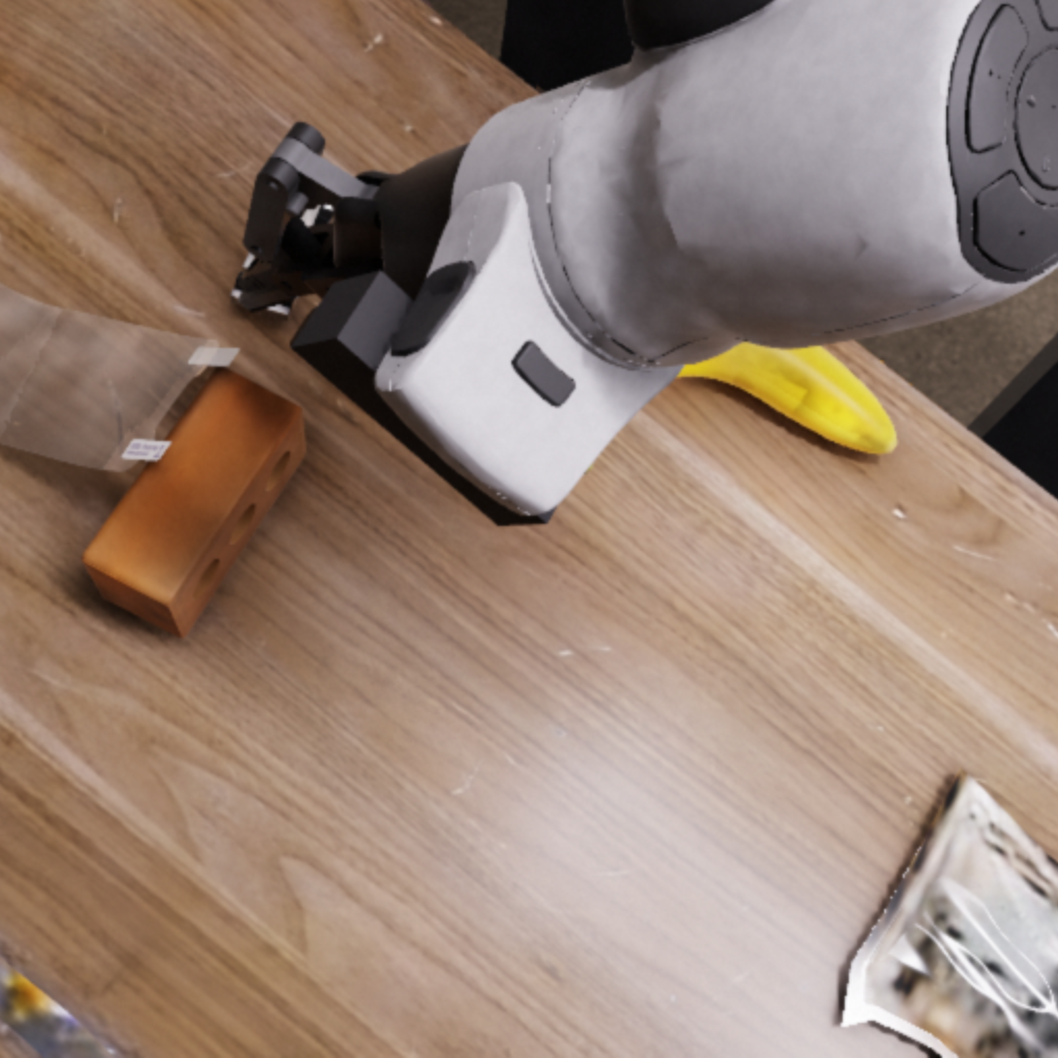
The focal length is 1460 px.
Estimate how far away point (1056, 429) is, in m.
1.09
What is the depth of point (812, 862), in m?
0.64
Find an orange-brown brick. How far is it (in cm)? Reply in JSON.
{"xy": [172, 497], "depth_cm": 58.6}
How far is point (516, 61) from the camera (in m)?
1.19
